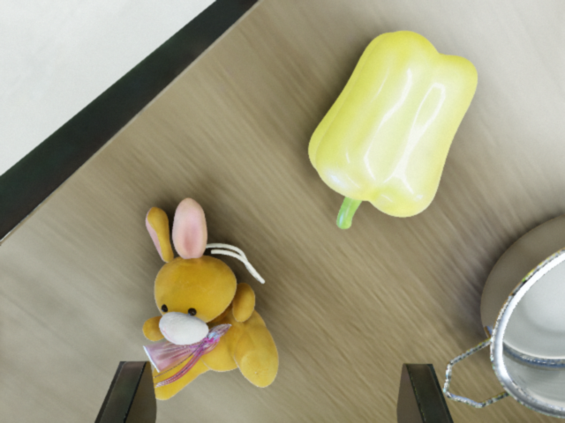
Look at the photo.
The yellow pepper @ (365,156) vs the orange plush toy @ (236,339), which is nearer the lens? the yellow pepper
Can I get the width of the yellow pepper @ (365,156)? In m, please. 0.044 m
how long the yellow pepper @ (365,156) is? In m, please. 0.071 m
